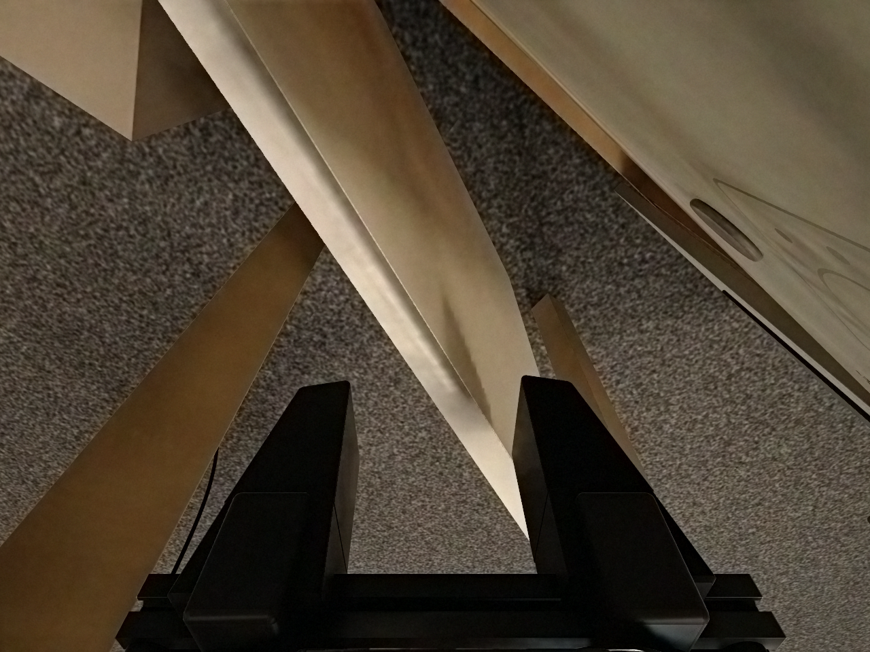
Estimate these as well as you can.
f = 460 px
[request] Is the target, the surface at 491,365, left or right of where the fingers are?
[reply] Right, that's it.
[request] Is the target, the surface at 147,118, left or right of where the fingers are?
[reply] Left, that's it.
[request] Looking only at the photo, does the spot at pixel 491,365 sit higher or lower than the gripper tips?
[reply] In the photo, the spot at pixel 491,365 appears higher than the gripper tips.
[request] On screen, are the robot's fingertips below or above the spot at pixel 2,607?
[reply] In the photo, the robot's fingertips are above the spot at pixel 2,607.
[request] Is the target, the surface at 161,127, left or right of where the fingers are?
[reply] Left, that's it.
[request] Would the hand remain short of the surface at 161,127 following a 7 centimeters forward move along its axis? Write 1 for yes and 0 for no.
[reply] 1
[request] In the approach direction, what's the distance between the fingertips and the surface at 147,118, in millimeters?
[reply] 127 millimeters in the pointing direction.
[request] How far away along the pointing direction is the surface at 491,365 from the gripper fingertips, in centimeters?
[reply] About 5.3 centimeters.
